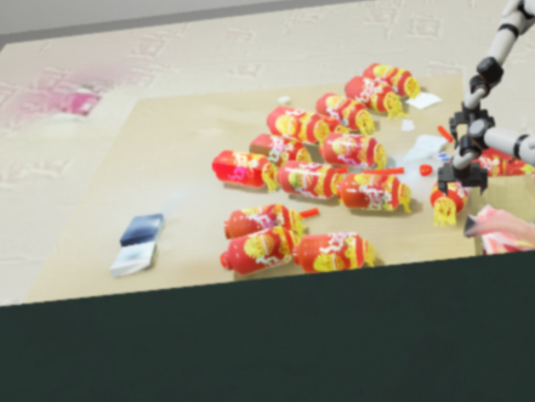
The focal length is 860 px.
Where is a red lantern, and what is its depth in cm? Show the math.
Pixel: (256, 173)
Endpoints: (242, 185), (249, 153)
Span in the image = sqrt((249 - 242)^2 + (185 - 153)^2) = 33 px
Actual span ≈ 10.7 cm
Distance from the camera = focal length * actual span / span in the image = 860 * 10.7 / 33 = 278.8 cm
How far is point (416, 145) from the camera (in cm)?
293.1
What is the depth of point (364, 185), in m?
2.599
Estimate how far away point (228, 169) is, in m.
2.801
